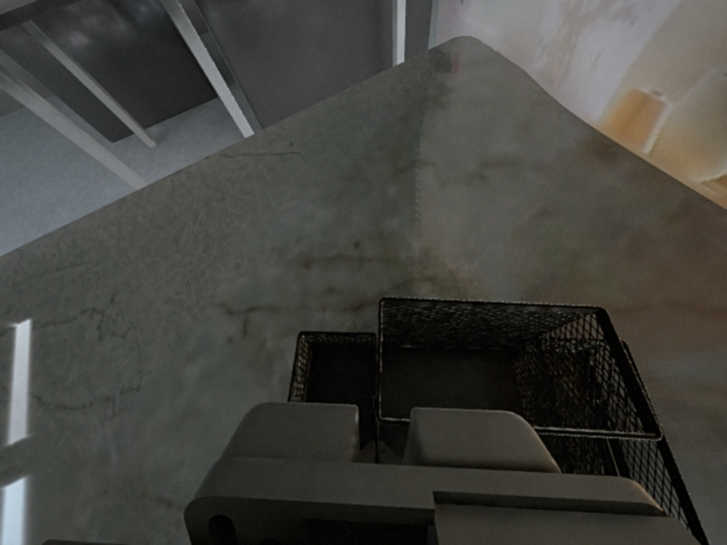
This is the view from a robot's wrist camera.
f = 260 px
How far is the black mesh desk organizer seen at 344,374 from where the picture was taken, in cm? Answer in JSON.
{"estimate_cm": 19.7}
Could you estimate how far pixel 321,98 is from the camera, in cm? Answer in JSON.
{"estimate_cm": 134.2}
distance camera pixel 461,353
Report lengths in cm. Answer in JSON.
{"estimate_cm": 20.0}
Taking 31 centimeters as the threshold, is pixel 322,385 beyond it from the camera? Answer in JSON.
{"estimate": false}
